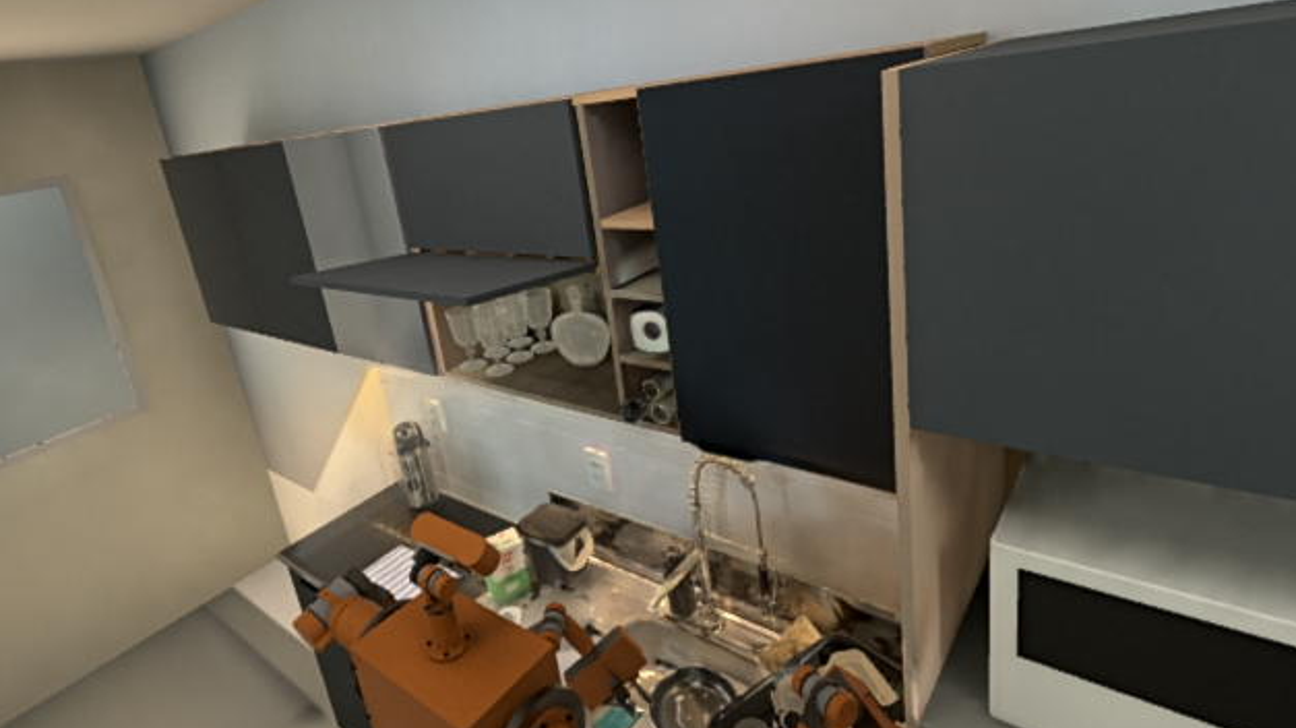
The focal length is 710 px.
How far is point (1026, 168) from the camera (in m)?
0.646
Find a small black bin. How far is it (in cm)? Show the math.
Position in the image: (548, 536)
Endpoints: (543, 505), (571, 582)
Size in pixels = sqrt((571 - 543)^2 + (582 - 505)^2) = 82 px
Real size: about 22.4 cm
Distance from the camera = focal length * real size / size in pixels = 710 * 22.4 / 82 = 194.0 cm
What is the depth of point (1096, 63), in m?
0.590
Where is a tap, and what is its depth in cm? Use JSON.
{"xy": [712, 625], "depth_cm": 173.2}
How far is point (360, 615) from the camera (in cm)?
121.1
